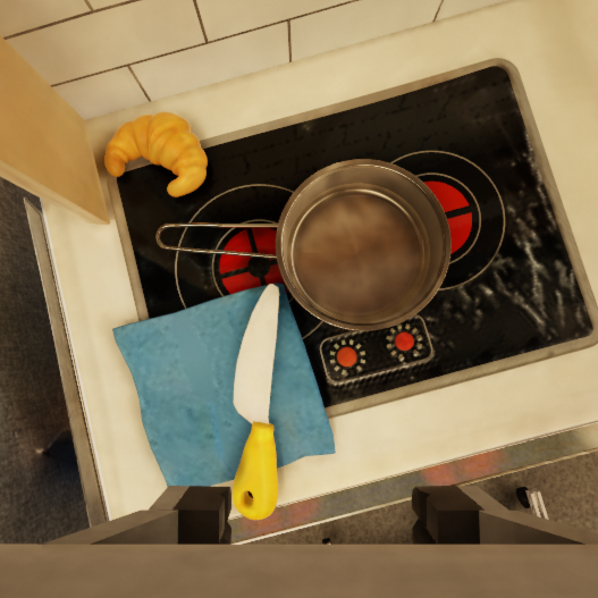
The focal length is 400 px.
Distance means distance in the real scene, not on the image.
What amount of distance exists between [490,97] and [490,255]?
0.104m

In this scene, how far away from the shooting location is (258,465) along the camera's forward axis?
227 mm

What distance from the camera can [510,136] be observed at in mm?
265

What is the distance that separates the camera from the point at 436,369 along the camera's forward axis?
0.815 feet

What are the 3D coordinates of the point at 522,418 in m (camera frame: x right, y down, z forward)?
(0.137, 0.074, 0.248)

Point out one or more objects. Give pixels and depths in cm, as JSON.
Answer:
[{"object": "golden orange croissant", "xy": [173, 153], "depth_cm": 24.8}, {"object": "silver metal pot", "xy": [365, 267], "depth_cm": 25.6}, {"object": "toy knife", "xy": [266, 490], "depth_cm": 22.6}]

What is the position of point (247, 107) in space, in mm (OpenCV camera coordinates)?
(-34, -128, 275)

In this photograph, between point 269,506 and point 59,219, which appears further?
point 59,219

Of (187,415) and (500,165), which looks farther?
(500,165)

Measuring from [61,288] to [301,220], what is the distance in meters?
0.163

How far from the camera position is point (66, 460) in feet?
1.383

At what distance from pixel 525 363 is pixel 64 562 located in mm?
264

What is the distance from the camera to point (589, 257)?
0.259 m

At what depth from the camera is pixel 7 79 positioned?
0.639 feet

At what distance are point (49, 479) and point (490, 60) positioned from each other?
516 millimetres

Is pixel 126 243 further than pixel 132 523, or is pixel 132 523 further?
pixel 126 243

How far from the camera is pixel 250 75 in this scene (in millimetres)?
277

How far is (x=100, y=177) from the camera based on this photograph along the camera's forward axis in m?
0.271
